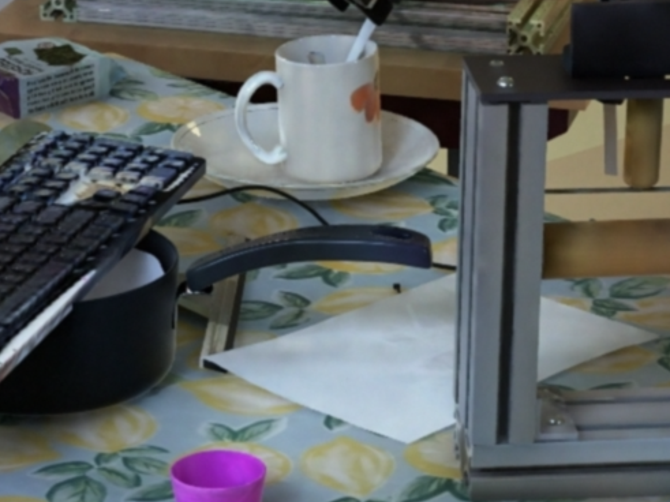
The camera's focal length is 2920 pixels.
The distance from point (283,281) to the white mug located at (325,134) is 0.21 meters.
The distance between the lens and the pink cup located at (224,501) is 1.74 meters.
The white mug located at (325,134) appears at a camera distance of 2.33 meters.
The distance from the camera to the black pan located at (83,355) comes out to 1.90 meters.
